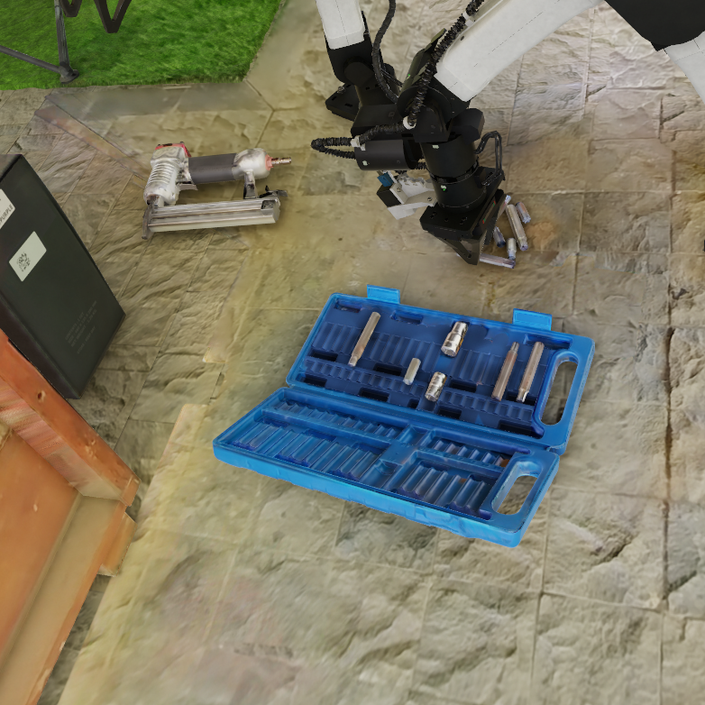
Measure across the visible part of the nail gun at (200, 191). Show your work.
True size: about 21.9 cm
Endpoints: (144, 189), (288, 195)
Size in the image = sqrt((288 - 144)^2 + (195 - 189)^2) = 144 px
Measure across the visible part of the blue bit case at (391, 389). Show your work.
True size: about 32.0 cm
Endpoints: (295, 360), (566, 443)
Size in the image = sqrt((566 - 295)^2 + (443 - 360)^2) = 283 px
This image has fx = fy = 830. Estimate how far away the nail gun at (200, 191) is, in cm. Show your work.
Depth = focal length * true size / size in the image = 830 * 21.9 / 144 = 126.2 cm
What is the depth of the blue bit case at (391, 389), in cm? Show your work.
Depth = focal length * true size / size in the image = 830 * 32.0 / 283 = 93.9 cm
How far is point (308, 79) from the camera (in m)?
1.40
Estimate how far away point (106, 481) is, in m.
0.82
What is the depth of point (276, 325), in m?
1.04
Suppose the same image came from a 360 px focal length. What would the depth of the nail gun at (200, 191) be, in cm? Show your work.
Depth = focal length * true size / size in the image = 360 * 21.9 / 144 = 54.7 cm
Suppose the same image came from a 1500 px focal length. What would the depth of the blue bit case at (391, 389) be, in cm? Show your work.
Depth = focal length * true size / size in the image = 1500 * 32.0 / 283 = 169.6 cm
